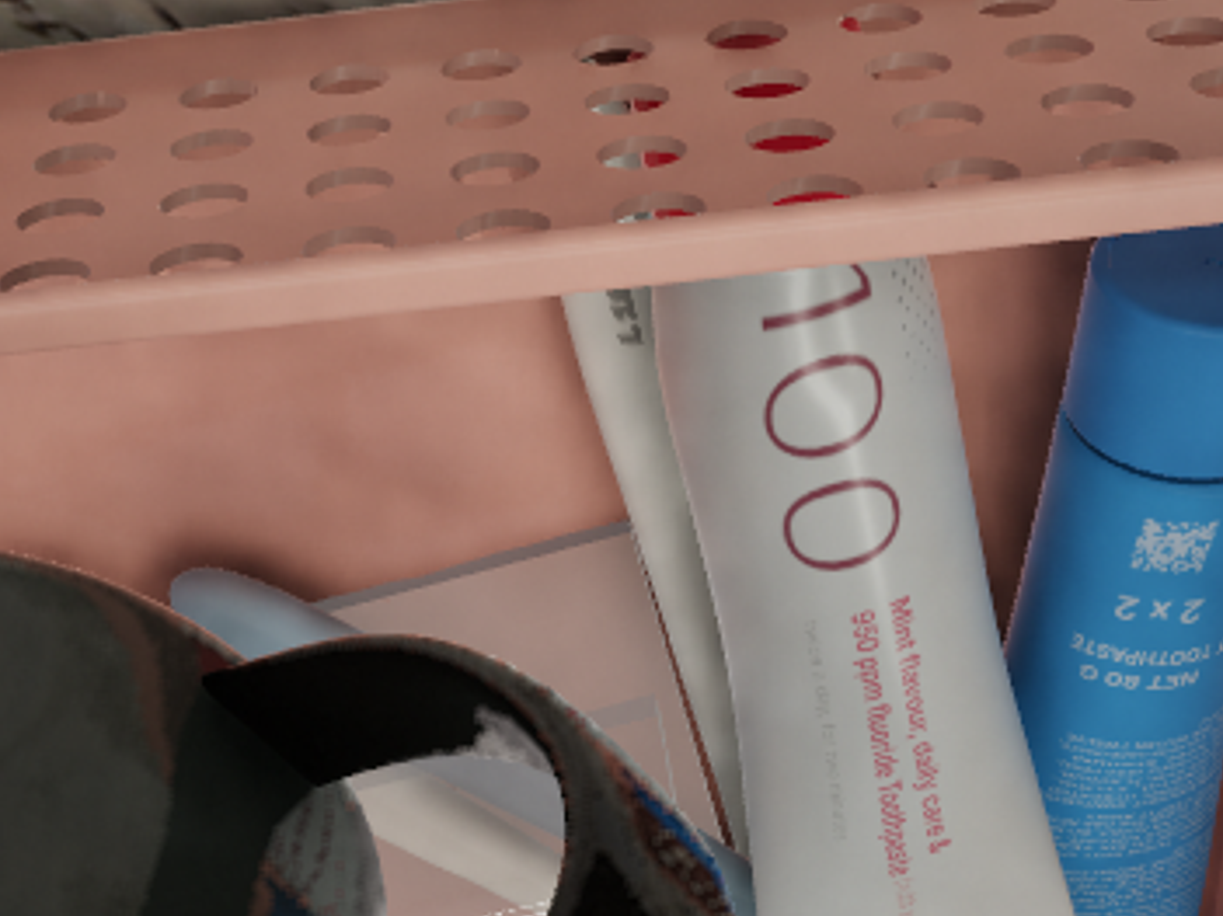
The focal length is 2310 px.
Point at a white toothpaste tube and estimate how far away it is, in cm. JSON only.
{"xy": [907, 673], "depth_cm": 29.8}
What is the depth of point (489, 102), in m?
0.251
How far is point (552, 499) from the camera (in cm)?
32.2
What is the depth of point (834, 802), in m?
0.311
